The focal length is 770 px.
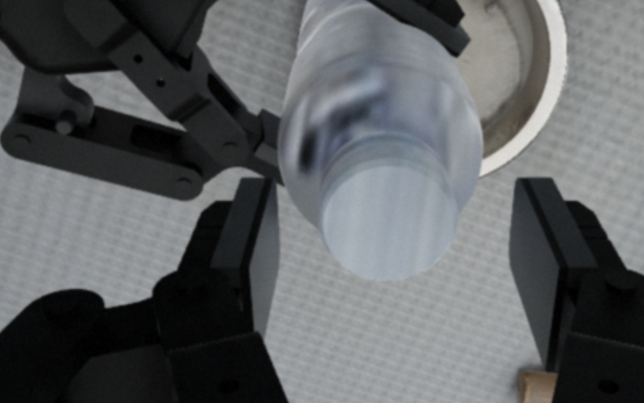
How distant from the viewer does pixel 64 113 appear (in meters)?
0.229

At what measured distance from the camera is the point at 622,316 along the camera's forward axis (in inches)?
4.36

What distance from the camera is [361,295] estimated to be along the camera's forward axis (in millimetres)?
495

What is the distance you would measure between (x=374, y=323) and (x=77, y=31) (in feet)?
1.099

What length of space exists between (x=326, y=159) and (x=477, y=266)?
313 mm

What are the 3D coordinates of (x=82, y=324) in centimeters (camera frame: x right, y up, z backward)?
(-3.5, -1.8, -11.3)

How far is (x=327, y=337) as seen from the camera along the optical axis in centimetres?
51.2

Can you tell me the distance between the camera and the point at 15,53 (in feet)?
0.707

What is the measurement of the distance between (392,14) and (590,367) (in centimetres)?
14.5

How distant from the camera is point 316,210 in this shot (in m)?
0.202

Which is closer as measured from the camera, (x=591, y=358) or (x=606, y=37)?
(x=591, y=358)

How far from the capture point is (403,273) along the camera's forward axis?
0.573 feet

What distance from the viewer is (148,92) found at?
217mm

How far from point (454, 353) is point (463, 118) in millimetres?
352

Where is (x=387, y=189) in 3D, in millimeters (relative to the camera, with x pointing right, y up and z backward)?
(14, 3, -165)

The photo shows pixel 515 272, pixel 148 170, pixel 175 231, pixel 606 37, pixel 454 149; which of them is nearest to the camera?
pixel 515 272

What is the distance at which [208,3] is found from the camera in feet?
0.697

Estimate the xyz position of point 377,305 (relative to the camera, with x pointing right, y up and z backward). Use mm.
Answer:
(36, -68, -499)

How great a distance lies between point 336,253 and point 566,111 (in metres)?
0.301

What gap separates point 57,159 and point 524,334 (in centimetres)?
36.3

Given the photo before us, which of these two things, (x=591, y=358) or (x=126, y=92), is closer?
(x=591, y=358)

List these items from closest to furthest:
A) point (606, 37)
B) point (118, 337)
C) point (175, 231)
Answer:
point (118, 337) < point (606, 37) < point (175, 231)

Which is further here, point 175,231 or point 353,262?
point 175,231
